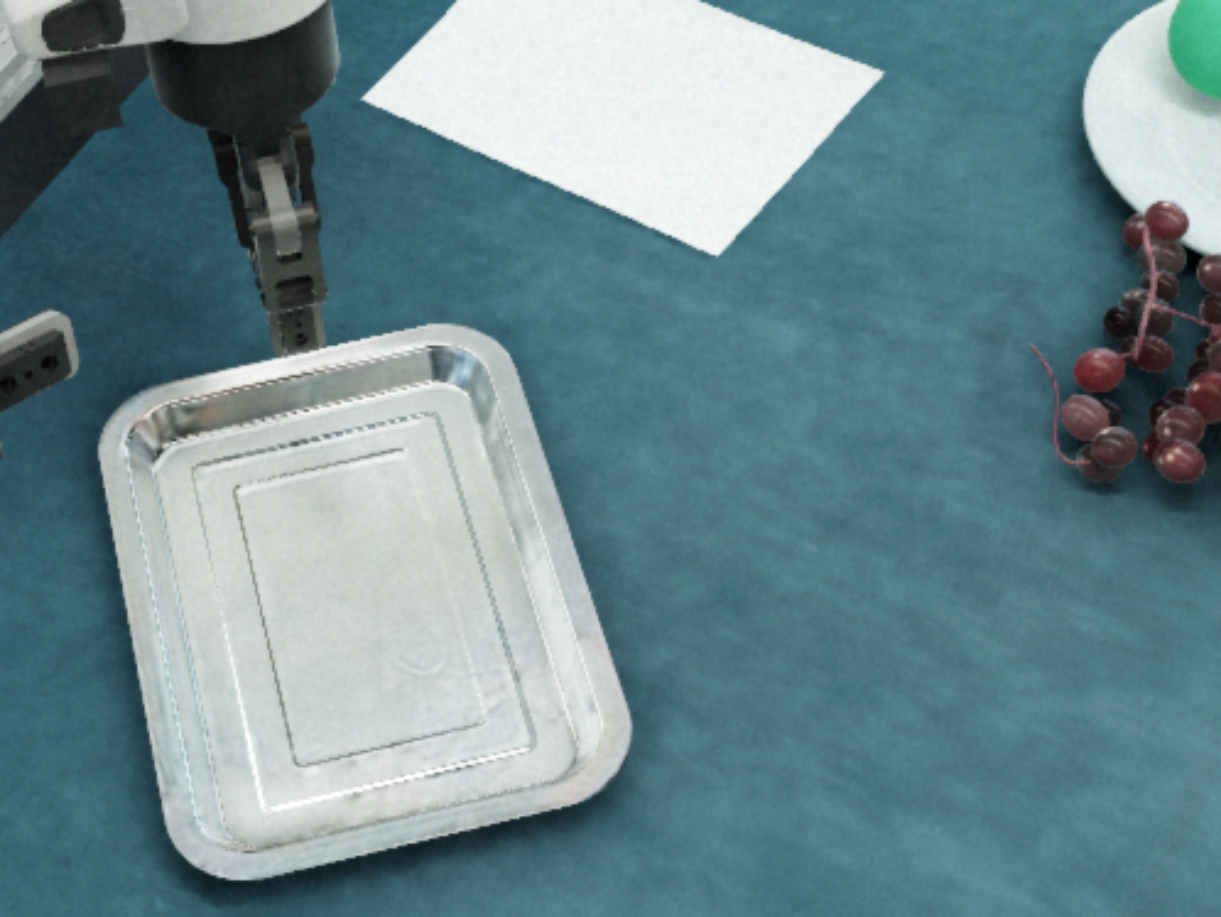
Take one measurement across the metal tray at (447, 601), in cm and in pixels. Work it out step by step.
Real size ~ 18.4 cm
Edge pixels: (134, 649), (573, 544)
Apparent size = sqrt((573 - 134)**2 + (649 - 544)**2) = 451 px
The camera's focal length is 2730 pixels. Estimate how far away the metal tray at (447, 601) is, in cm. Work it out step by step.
Distance = focal length * real size / apparent size = 2730 * 18.4 / 451 = 111.4 cm
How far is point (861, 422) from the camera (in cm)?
118.4
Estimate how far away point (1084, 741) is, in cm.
106.5
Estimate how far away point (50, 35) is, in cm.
101.6
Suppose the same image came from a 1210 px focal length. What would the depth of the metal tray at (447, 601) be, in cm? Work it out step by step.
Distance = focal length * real size / apparent size = 1210 * 18.4 / 451 = 49.4 cm
